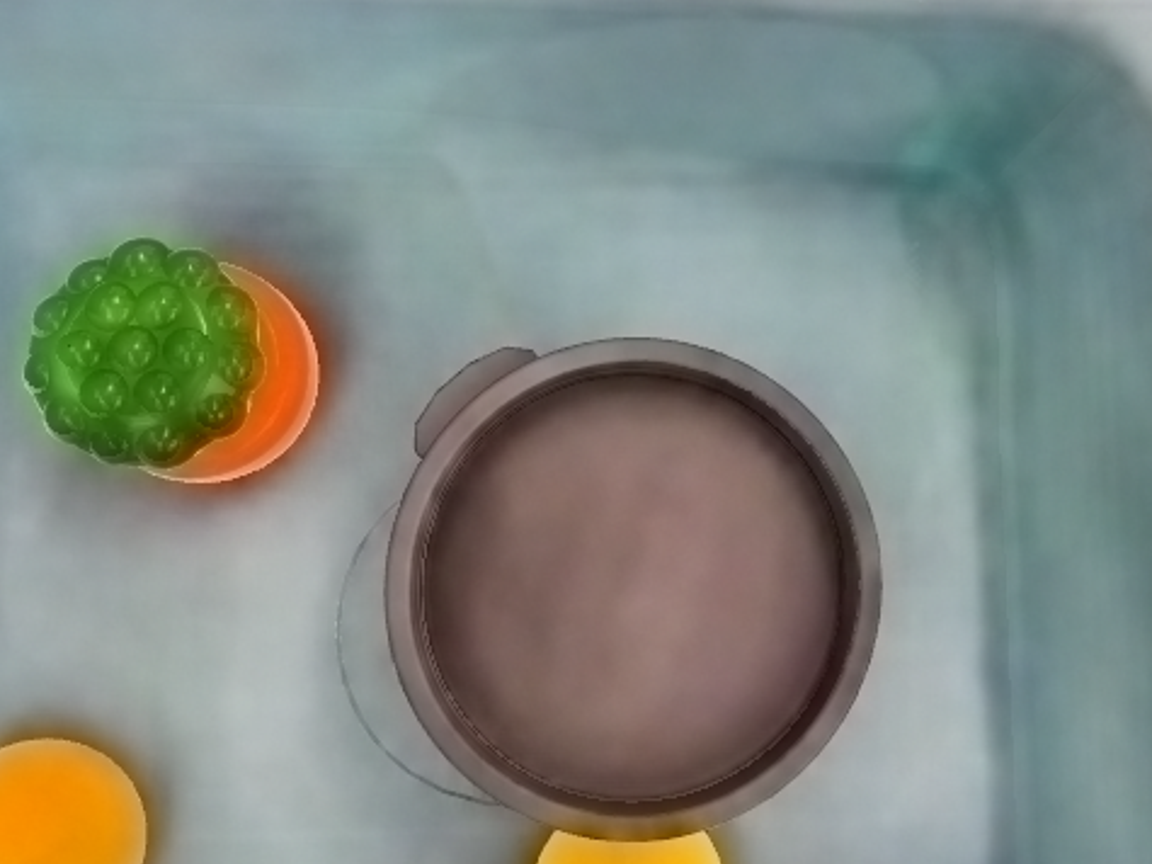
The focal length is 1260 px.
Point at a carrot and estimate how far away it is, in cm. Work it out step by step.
Pixel: (141, 338)
Edges: (31, 327), (316, 395)
Size in pixels = √((316 − 31)² + (395 − 327)²) = 293 px
True size ≈ 4.3 cm
Depth = focal length × true size ÷ size in pixels = 1260 × 4.3 ÷ 293 = 18.5 cm
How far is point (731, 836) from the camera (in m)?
0.219
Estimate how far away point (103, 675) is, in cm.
21.2
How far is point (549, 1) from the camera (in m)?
0.184
